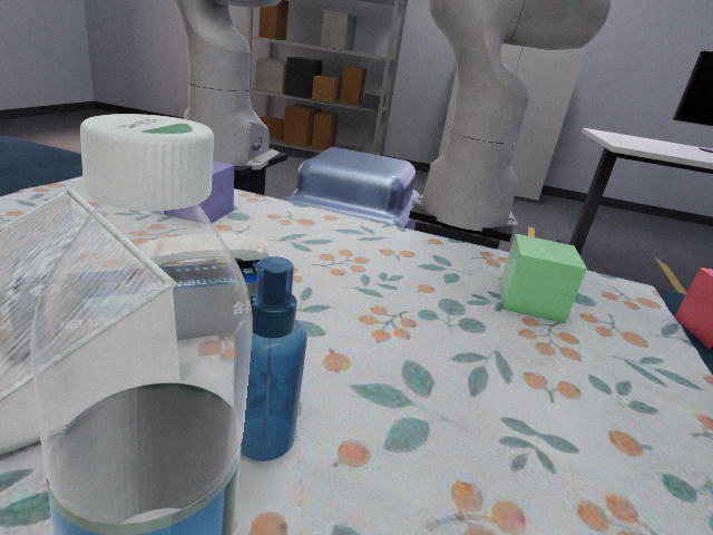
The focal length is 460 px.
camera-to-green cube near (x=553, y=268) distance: 50.1cm
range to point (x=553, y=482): 31.8cm
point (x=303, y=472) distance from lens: 29.7cm
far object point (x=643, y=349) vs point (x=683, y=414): Point (x=643, y=349)
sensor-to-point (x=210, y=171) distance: 13.1cm
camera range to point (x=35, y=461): 27.8cm
